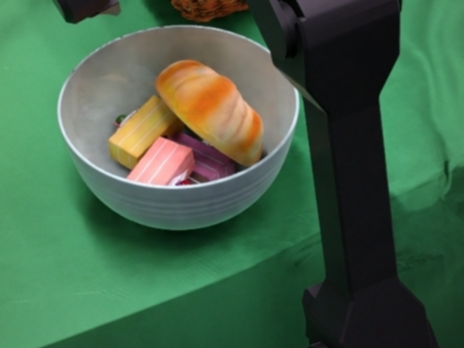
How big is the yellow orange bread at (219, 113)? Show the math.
Physical span ~ 10.6 cm
Endpoints: (170, 64), (260, 155)
Apparent span = sqrt((260 - 170)**2 + (155 - 64)**2) = 128 px
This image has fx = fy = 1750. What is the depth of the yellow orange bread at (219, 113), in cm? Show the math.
Depth = focal length * physical span / apparent span = 1750 * 10.6 / 128 = 144.9 cm
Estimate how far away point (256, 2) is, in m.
1.08
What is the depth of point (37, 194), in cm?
150.7
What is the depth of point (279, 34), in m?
1.07
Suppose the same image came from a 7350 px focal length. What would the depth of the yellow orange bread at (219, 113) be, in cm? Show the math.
Depth = focal length * physical span / apparent span = 7350 * 10.6 / 128 = 608.7 cm
